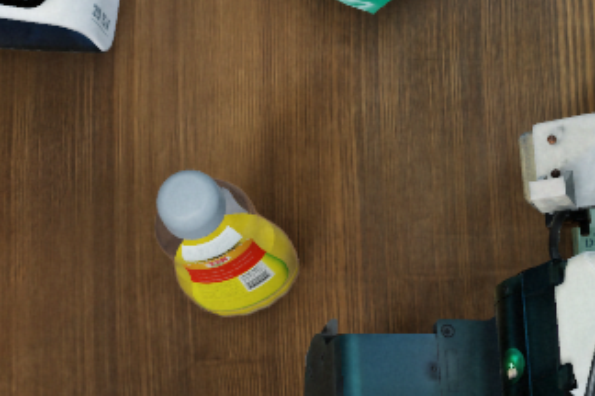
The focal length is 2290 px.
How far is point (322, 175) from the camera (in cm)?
139.5
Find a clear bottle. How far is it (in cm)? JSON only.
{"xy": [221, 277], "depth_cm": 129.3}
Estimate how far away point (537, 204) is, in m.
1.22
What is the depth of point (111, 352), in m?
1.37
